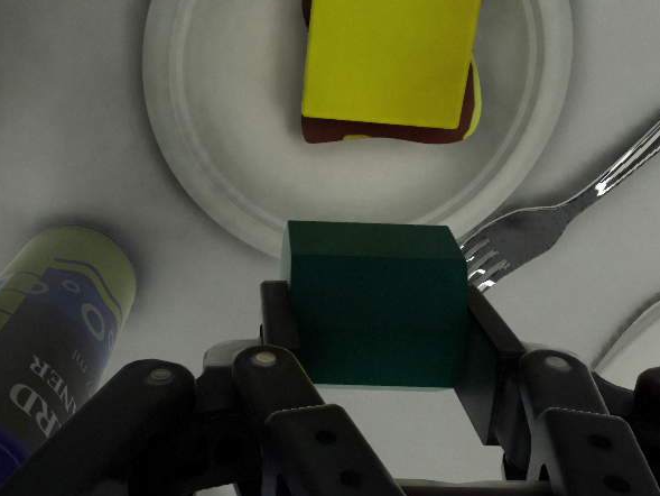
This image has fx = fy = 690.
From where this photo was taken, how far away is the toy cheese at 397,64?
9.5 in
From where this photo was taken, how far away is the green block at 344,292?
6.1 in
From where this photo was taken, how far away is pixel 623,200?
11.6 in
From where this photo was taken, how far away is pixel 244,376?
4.6 in
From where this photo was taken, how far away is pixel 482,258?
11.7 in
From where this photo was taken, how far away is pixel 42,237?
10.2 in
